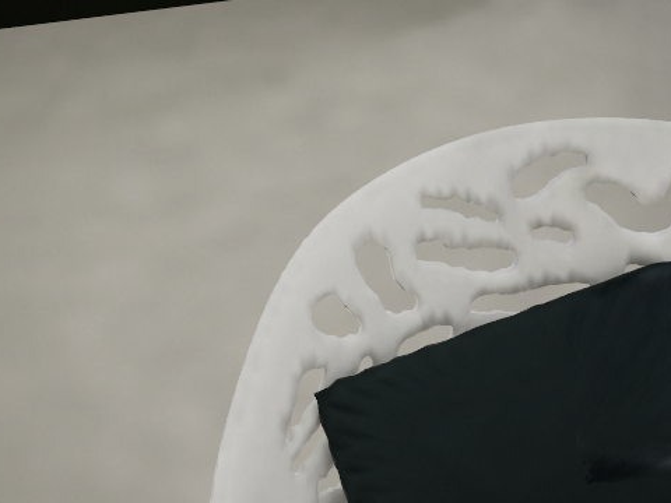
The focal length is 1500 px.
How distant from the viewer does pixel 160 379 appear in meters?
2.237

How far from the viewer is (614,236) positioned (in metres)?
1.129

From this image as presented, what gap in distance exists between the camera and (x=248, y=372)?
102.9cm

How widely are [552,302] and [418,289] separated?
3.98 inches

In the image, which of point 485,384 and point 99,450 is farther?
point 99,450

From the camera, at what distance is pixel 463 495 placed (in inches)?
43.10

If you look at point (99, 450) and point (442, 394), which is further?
point (99, 450)

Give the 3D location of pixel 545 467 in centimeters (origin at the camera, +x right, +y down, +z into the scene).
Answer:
(15.6, 16.0, 111.4)

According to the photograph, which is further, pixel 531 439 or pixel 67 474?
pixel 67 474

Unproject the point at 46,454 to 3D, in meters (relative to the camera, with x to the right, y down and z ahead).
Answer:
(-0.408, 0.287, 2.122)

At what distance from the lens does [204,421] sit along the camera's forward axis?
2.153m

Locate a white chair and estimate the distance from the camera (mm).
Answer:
(536, 264), 1124 mm

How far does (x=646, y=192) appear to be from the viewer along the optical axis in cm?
112.2

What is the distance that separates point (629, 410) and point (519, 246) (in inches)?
5.95

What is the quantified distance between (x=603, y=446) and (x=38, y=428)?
122.1 centimetres

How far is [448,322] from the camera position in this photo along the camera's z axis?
111.5cm

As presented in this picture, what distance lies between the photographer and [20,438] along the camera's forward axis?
7.070 ft
